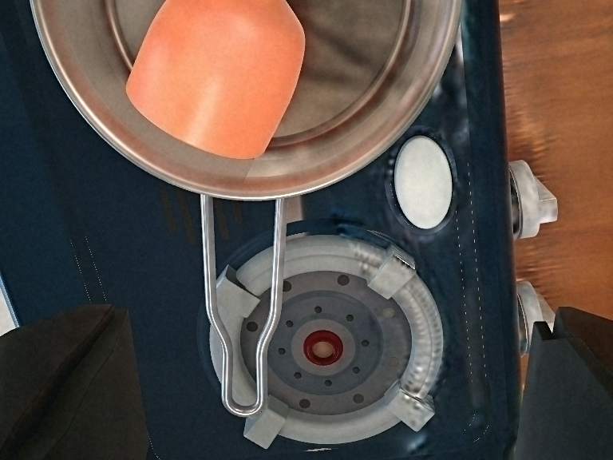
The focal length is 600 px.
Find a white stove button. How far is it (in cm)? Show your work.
Pixel: (425, 188)
Edges: (423, 135), (423, 228)
Size in pixels = 228 - 135 = 93 px
True size ≈ 2.9 cm
Depth = focal length * true size / size in pixels = 600 * 2.9 / 93 = 18.7 cm
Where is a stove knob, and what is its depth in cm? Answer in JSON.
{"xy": [534, 202], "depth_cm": 20.1}
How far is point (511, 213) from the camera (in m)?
0.196
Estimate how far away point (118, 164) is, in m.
0.192
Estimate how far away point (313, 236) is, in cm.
19.5
